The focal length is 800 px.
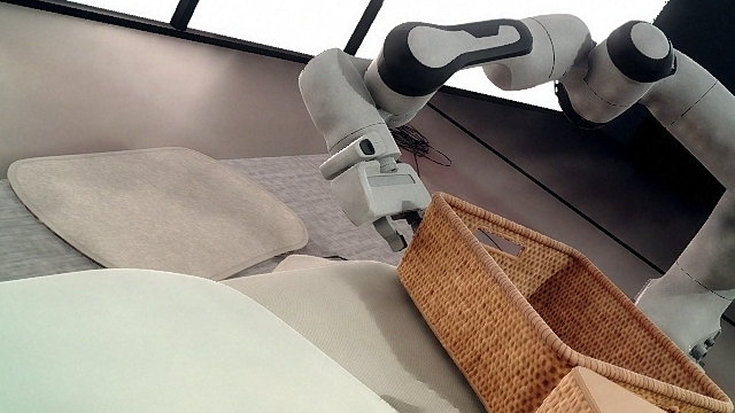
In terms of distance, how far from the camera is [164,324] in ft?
2.256

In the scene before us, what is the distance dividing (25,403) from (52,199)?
1.247m

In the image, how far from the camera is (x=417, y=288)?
102.5cm

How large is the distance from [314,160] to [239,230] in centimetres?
80.7

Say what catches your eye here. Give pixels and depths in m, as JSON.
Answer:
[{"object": "beige-grey flat rounded rectangle", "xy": [122, 210], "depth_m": 1.804}]

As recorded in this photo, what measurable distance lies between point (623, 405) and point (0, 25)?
2285 millimetres

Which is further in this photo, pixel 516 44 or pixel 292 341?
pixel 516 44

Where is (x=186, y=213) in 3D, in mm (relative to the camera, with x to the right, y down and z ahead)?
(-439, 18, 1946)

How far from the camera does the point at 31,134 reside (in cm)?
192.3

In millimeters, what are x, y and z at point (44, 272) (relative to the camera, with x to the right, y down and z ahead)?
(-597, 122, 1481)

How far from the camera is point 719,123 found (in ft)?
4.178

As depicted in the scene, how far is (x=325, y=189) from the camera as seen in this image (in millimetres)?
2589

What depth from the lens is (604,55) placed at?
1242 mm

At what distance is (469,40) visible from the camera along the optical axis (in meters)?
1.095

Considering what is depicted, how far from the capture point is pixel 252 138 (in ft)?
8.781

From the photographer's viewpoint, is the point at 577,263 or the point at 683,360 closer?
the point at 683,360

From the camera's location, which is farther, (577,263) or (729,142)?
(729,142)

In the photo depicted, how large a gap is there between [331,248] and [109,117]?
28.30 inches
